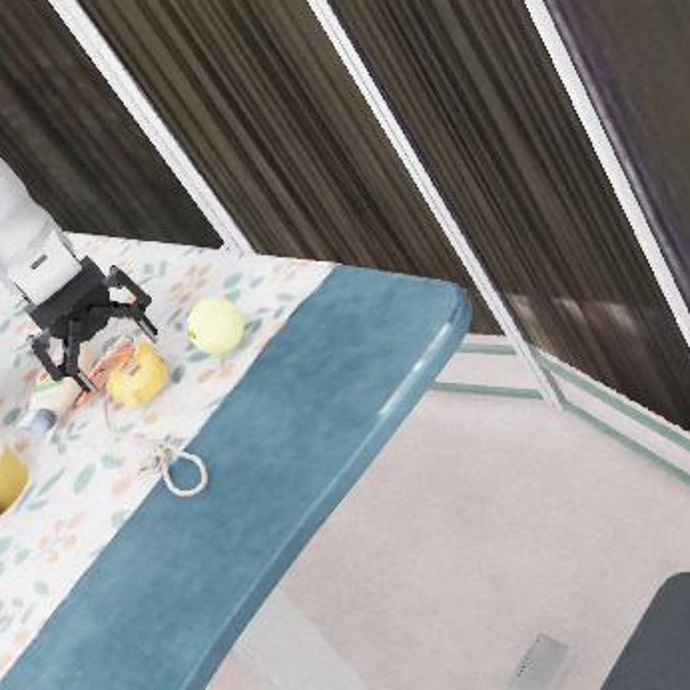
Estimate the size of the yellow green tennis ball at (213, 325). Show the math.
Physical span ~ 6.5 cm
Opposite edges: (187, 325), (243, 325)
Span in pixels = 243 - 187 = 56 px
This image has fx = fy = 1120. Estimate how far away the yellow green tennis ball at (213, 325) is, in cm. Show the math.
Depth = focal length * physical span / span in pixels = 1120 * 6.5 / 56 = 130.0 cm
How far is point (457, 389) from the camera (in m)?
2.191
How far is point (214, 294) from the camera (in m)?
1.459
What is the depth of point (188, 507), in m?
1.163
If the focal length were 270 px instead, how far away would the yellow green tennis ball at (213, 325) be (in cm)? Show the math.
Depth = focal length * physical span / span in pixels = 270 * 6.5 / 56 = 31.3 cm
